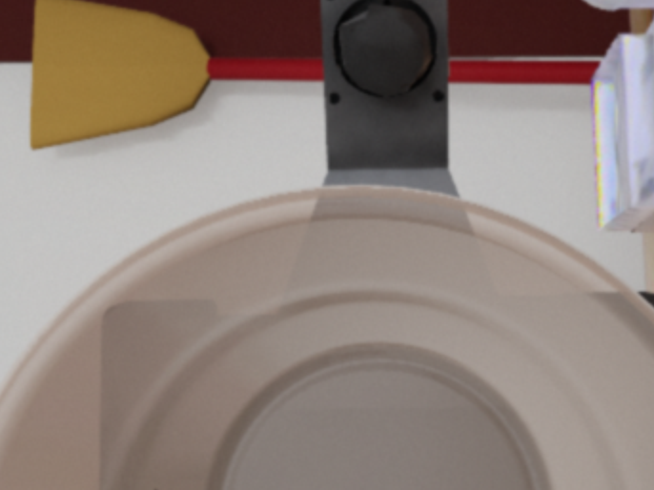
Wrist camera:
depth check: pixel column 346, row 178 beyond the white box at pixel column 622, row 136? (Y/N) N
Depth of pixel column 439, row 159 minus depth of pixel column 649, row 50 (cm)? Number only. -61.5
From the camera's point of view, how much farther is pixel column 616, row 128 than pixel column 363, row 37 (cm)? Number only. 72.9
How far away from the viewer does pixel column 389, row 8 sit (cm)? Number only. 25.2
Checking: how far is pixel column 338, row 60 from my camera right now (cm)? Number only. 26.7
